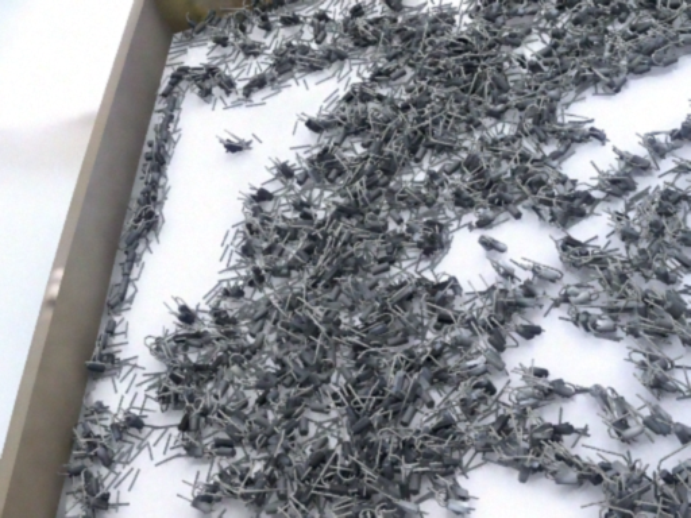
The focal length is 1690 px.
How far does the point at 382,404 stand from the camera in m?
0.394

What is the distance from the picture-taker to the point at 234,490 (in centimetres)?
38.6

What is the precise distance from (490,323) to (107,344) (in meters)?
0.113

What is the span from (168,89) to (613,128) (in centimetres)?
16.4

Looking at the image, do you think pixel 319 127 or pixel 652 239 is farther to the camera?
pixel 319 127

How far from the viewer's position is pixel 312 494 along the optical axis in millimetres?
382

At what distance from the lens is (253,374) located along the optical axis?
426 millimetres

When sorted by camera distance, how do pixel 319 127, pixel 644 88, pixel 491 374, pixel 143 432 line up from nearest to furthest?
pixel 491 374, pixel 143 432, pixel 644 88, pixel 319 127

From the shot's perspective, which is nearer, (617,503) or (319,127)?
(617,503)

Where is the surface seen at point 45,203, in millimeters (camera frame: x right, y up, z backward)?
(-94, 17, -526)

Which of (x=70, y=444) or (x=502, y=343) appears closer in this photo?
(x=502, y=343)

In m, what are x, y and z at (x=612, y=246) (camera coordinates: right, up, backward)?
(0.066, 0.003, -0.415)

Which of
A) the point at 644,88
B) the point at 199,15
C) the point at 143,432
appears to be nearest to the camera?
the point at 143,432

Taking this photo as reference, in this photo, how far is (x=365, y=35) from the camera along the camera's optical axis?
1.736 feet

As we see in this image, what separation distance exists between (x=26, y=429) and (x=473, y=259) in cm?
11.9

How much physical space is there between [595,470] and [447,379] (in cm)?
5.3

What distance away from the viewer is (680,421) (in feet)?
1.191

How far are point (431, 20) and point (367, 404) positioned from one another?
16.6cm

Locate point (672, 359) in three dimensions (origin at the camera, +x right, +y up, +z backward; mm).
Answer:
(72, -22, -373)

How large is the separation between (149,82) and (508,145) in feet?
0.475

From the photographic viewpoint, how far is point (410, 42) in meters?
0.520

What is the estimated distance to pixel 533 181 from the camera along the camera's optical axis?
1.442 ft

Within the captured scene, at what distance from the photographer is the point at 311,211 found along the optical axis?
18.46 inches
